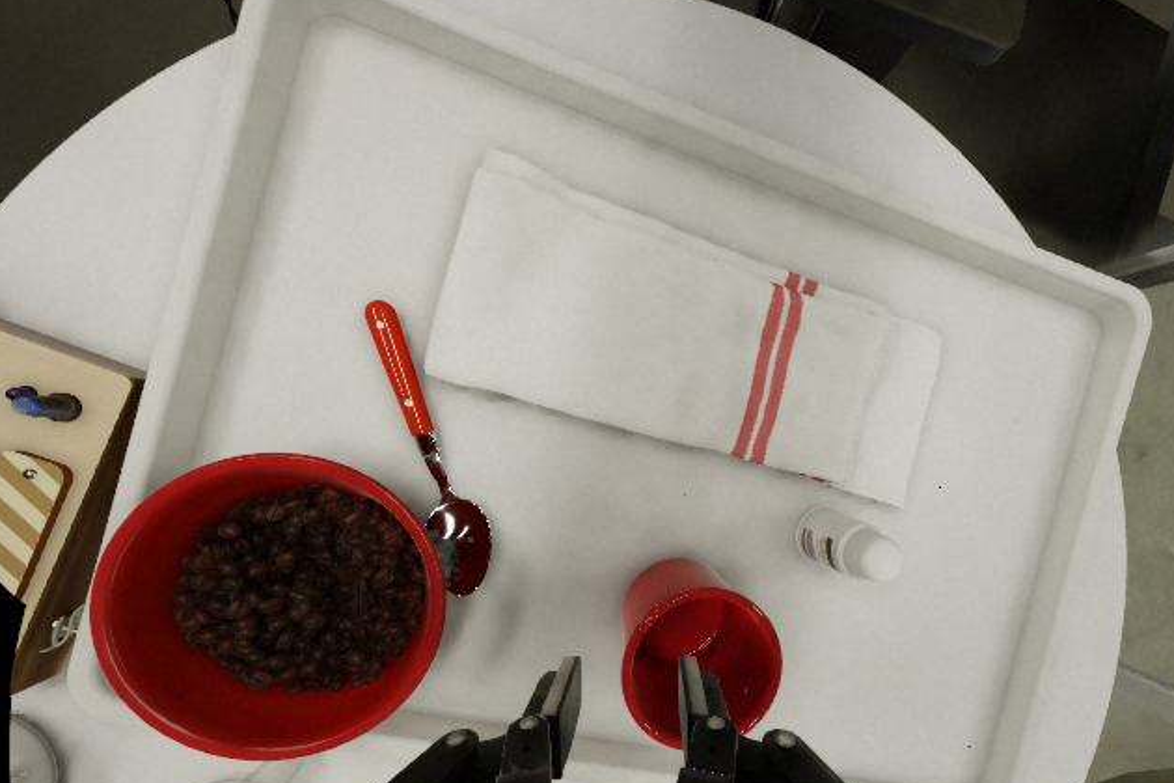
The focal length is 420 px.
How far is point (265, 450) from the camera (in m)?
0.263
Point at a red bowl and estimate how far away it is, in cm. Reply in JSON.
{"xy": [133, 649], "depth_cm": 21.3}
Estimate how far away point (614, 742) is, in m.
0.301
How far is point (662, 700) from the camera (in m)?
0.259
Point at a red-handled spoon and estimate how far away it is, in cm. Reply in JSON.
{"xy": [468, 524], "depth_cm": 28.1}
